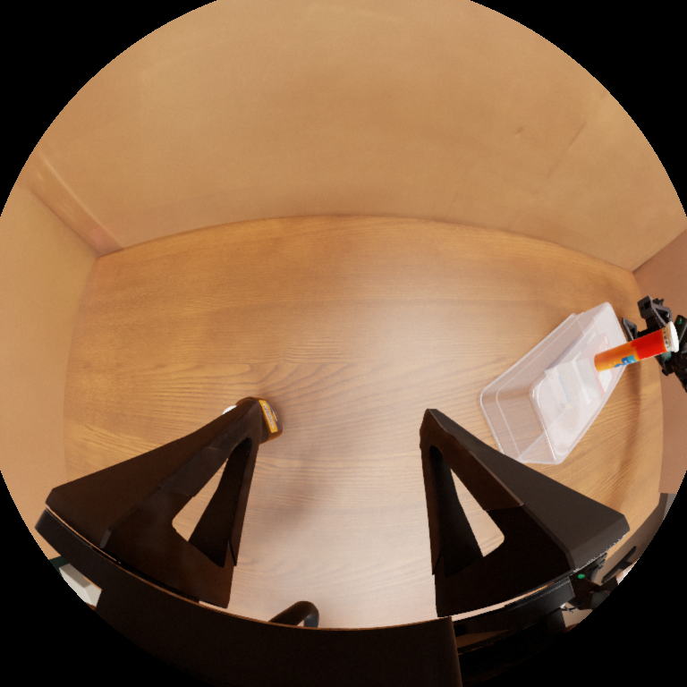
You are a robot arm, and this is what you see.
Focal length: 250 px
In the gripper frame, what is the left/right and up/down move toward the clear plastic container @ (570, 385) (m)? 0.279 m to the right, 0.076 m down
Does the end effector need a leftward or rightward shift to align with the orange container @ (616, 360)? right
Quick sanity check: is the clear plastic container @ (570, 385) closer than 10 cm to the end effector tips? no
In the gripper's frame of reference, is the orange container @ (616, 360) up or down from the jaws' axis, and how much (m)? 0.034 m down
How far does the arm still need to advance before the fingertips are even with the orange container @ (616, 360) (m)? 0.089 m
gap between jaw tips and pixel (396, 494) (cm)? 25.4 cm
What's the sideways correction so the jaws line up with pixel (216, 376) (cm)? 17.5 cm to the left
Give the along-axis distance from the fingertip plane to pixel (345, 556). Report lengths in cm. 2.5 cm
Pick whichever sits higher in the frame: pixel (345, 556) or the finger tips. the finger tips
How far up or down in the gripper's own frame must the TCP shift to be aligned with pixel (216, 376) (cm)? 11.2 cm down
